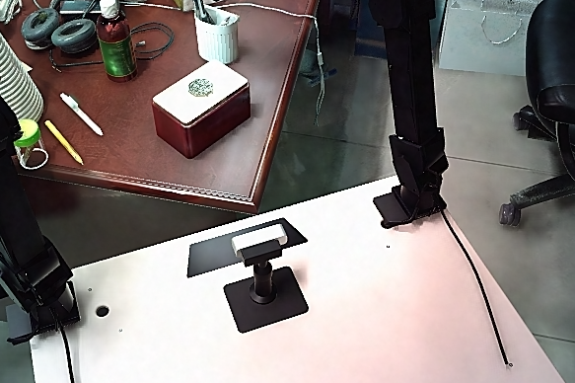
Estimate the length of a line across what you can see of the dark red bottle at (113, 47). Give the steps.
Physical size ≈ 5.9 cm
Edges: (101, 50), (133, 44)
Apparent size = √((133 - 101)² + (50 - 44)²) = 33 px
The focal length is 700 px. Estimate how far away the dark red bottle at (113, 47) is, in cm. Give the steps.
Distance from the camera = focal length · physical size / apparent size = 700 · 5.9 / 33 = 125.2 cm
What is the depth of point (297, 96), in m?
2.349
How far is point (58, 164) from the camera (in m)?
1.218
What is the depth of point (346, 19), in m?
2.636
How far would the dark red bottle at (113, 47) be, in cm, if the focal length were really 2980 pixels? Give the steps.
Distance from the camera = focal length · physical size / apparent size = 2980 · 5.9 / 33 = 532.8 cm
